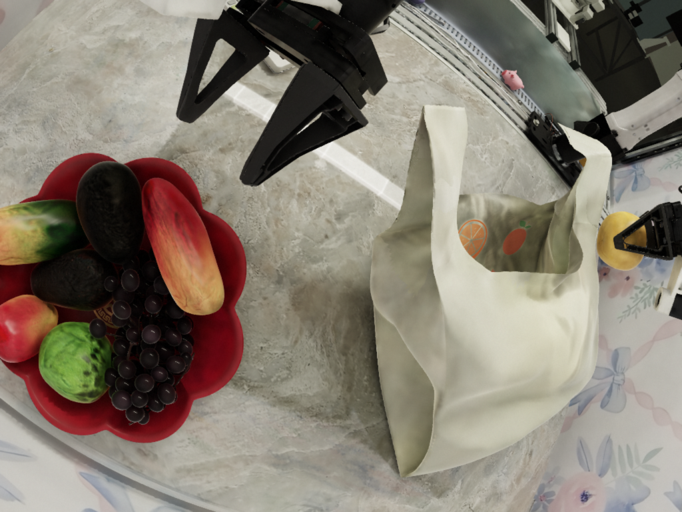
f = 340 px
**Question:** Of the yellow round fruit @ (621, 258) and the dark avocado @ (104, 227), which lies nearer to the camera?
**Answer:** the dark avocado

**Question:** For this image, determine the depth of the cream bag @ (474, 290). No need to be exact. Don't use digits.
**Answer:** nine inches

**Question:** Distance of point (20, 239) from the lens? No need to be exact. Don't use digits.
**Answer:** seven inches

